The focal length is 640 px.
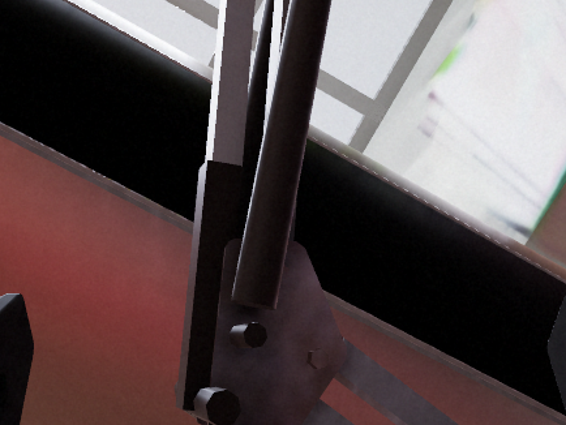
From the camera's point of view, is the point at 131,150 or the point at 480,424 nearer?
the point at 131,150

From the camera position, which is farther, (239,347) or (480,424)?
(480,424)

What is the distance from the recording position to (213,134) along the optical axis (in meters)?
0.18

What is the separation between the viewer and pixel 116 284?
0.36 meters

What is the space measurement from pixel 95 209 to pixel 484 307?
10.32 inches

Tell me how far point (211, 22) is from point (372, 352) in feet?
4.92

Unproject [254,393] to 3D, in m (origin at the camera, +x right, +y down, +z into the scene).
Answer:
(-0.007, 0.048, 0.169)

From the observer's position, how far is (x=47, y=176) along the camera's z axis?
35.5cm

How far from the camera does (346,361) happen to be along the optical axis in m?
0.18

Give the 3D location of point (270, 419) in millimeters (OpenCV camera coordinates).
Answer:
(-3, 54, 169)

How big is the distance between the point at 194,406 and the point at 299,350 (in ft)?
0.10

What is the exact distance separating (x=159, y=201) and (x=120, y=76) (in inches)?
3.44

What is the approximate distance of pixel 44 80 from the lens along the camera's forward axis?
0.37 meters

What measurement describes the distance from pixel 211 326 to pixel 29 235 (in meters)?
0.22

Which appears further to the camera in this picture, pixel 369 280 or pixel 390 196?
pixel 390 196

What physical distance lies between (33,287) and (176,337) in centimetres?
8.6

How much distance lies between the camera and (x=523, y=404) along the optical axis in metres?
0.43

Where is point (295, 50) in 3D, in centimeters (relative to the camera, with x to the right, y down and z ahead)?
(0.3, -4.5, 17.9)

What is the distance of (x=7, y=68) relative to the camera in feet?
1.18

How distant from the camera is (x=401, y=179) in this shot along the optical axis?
20.38 inches

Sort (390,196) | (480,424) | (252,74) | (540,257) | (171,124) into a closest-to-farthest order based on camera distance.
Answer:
(252,74)
(171,124)
(480,424)
(390,196)
(540,257)

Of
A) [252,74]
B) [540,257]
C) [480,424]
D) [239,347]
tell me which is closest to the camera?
[239,347]

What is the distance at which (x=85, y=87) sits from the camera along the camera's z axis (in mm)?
376
